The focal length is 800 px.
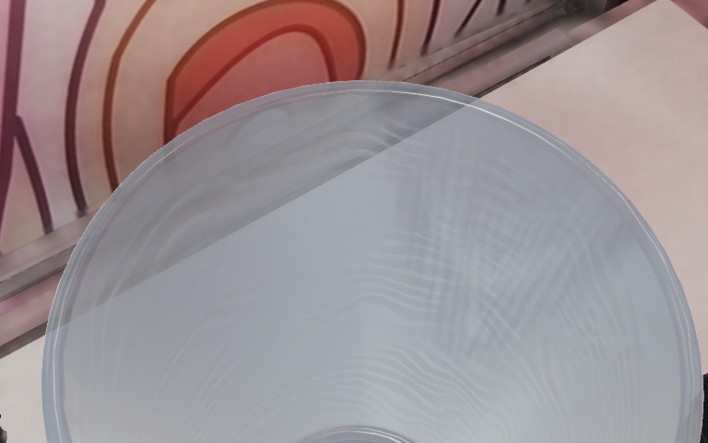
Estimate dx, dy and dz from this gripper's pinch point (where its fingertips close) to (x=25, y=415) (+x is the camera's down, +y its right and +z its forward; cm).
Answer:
(3.4, -9.4, 13.3)

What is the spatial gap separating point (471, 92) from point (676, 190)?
8.9cm

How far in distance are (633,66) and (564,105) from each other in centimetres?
3.7

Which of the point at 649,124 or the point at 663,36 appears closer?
the point at 649,124

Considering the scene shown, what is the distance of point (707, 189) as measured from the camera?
0.286 meters

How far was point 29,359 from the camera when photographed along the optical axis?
245 millimetres

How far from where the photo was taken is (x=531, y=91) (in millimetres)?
310

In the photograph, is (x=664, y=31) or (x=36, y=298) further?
(x=664, y=31)

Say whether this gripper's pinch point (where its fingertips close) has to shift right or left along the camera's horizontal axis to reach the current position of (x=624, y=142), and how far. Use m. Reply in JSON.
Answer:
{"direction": "right", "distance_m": 0.102}

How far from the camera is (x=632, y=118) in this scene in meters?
0.303

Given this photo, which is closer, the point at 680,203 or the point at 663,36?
the point at 680,203

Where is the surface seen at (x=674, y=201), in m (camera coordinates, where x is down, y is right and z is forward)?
(-0.007, 0.113, 0.283)

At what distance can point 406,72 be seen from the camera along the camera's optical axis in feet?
1.235

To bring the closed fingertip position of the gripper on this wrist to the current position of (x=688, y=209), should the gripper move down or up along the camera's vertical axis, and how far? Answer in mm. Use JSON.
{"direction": "up", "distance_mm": 27}

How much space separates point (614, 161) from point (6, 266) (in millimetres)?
236

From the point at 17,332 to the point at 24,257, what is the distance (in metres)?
0.060

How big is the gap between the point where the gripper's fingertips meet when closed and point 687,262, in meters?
0.202

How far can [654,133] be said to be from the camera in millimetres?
300

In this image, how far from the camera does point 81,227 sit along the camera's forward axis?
0.327 meters

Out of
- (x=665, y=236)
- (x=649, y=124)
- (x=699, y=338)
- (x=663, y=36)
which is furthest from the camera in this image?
(x=663, y=36)

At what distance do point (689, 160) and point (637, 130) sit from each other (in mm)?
21

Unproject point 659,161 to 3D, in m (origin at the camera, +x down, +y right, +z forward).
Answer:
(-0.022, 0.111, 0.293)

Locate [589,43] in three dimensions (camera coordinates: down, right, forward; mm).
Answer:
(-72, 95, 324)

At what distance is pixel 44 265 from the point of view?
325 millimetres

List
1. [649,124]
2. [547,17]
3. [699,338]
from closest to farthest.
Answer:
[699,338], [649,124], [547,17]

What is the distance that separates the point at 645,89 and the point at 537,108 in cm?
4.5
